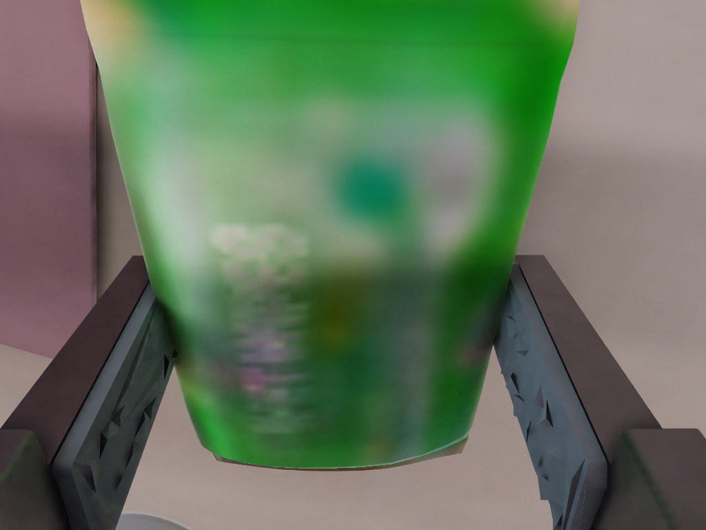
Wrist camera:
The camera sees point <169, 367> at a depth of 8.7 cm.
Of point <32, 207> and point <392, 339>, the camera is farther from point <32, 207>.
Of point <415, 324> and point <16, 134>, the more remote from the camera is point <16, 134>.
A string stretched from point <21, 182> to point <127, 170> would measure 11.4 cm.
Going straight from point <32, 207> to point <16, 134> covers 2.3 cm.
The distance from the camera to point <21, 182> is 16.2 cm.
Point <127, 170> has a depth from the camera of 6.8 cm.
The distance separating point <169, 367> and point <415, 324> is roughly 3.6 cm.
